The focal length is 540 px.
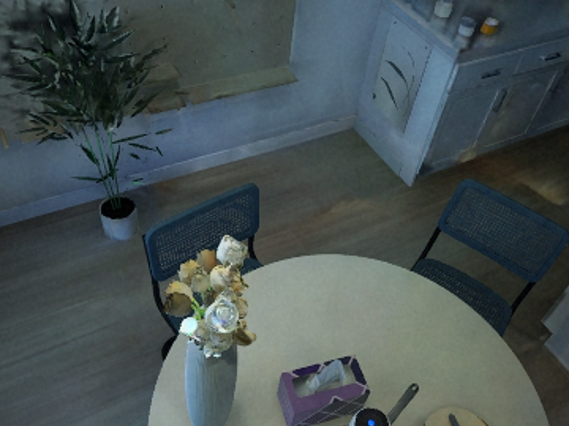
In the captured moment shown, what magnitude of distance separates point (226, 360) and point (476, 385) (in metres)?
0.85

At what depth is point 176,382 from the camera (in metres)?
1.54

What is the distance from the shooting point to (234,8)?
244.0 centimetres

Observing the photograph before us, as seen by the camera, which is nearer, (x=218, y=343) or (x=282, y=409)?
(x=218, y=343)

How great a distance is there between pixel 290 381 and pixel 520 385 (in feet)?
2.41

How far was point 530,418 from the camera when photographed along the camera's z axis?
5.146 feet

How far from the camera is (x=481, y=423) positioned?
1522mm

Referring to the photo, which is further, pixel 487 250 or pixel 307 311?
pixel 487 250

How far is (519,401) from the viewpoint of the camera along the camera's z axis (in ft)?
5.26

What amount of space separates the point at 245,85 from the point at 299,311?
1444 mm

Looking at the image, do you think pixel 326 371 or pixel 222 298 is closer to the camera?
pixel 222 298

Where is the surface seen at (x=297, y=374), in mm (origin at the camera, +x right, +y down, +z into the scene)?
(36, 433, 1457)

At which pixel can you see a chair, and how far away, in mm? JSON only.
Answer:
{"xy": [508, 314], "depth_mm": 2191}

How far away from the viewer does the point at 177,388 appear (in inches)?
60.12

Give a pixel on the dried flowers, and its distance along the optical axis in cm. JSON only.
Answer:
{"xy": [198, 276], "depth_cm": 104.2}

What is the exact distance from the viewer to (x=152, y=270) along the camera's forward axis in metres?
1.91

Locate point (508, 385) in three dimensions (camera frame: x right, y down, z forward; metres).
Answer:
(0.678, 0.525, 1.634)

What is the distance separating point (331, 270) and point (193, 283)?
89.6 centimetres

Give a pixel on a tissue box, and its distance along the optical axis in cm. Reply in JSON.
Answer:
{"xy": [304, 409], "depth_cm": 139.4}

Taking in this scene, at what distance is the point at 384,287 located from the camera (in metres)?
1.83
